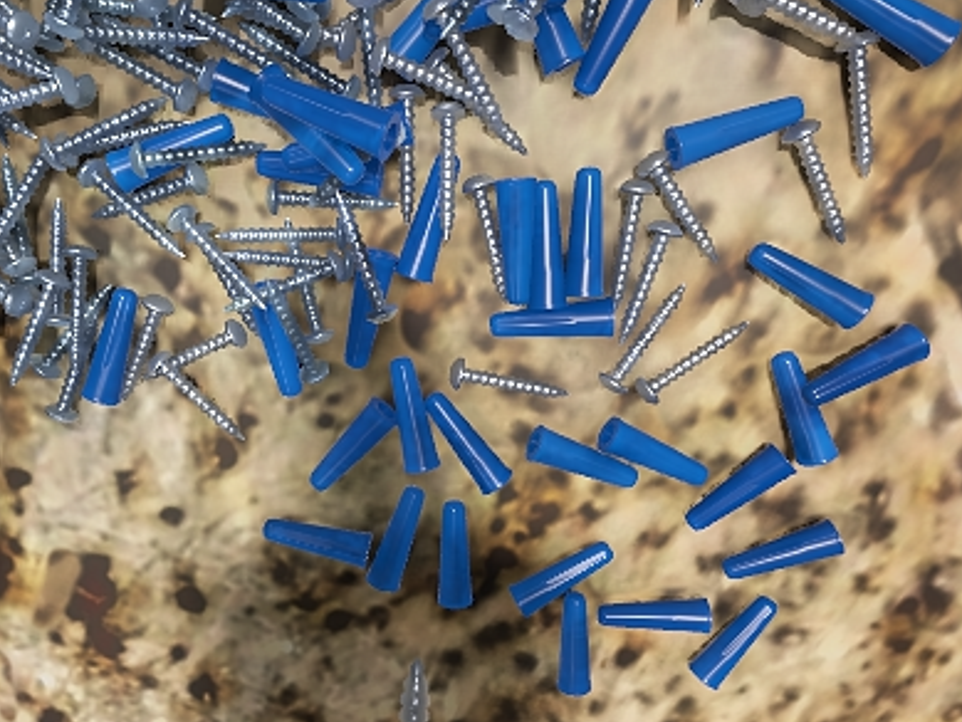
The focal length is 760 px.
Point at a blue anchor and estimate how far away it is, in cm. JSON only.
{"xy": [379, 574], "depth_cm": 19.5}
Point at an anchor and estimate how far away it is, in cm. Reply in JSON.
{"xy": [876, 359], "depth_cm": 17.1}
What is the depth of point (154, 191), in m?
0.17
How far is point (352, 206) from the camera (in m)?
0.17
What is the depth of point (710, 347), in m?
0.18
